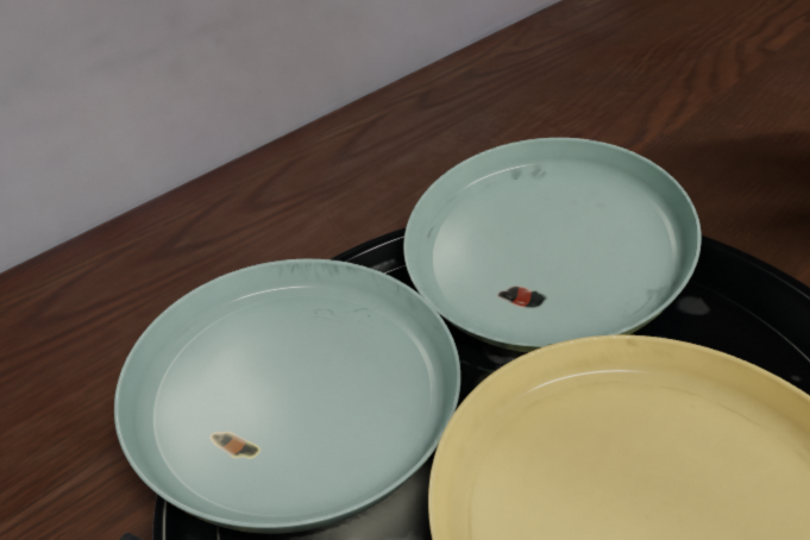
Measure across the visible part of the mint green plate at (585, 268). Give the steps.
Real span ≈ 18.6 cm
Edge pixels: (406, 266), (697, 216)
Span in the image = √((697 - 406)² + (266 - 216)²) = 295 px
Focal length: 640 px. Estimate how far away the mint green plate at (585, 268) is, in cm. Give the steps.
Depth = focal length · real span / span in the image = 640 · 18.6 / 295 = 40.4 cm
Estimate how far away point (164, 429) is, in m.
0.337
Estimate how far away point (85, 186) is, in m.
0.599
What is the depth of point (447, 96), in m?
0.740
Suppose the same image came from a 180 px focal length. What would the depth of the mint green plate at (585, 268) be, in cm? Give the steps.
Depth = focal length · real span / span in the image = 180 · 18.6 / 295 = 11.3 cm
